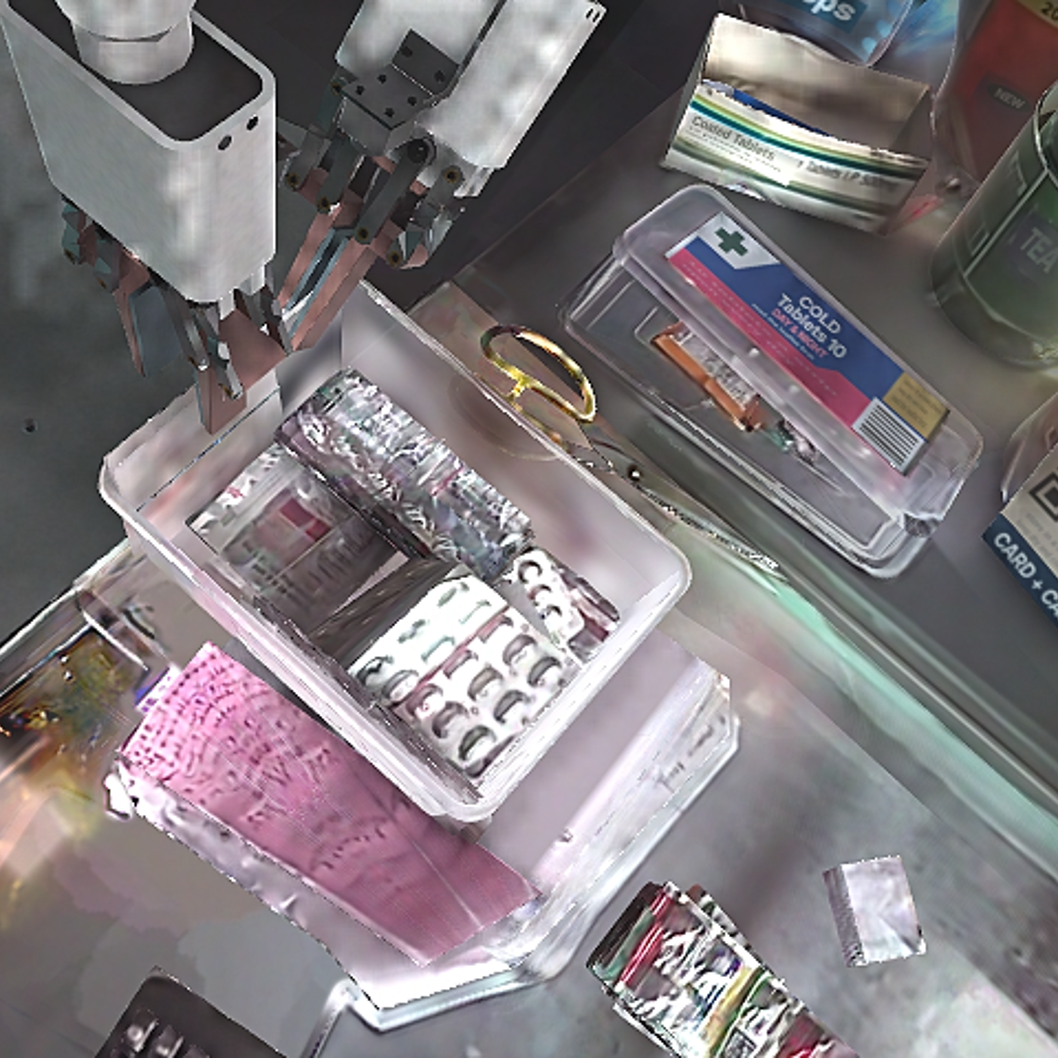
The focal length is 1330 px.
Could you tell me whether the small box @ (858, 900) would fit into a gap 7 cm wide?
yes
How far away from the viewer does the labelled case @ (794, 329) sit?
approx. 75.5 cm
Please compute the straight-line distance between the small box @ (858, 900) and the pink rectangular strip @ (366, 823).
approx. 23.7 cm
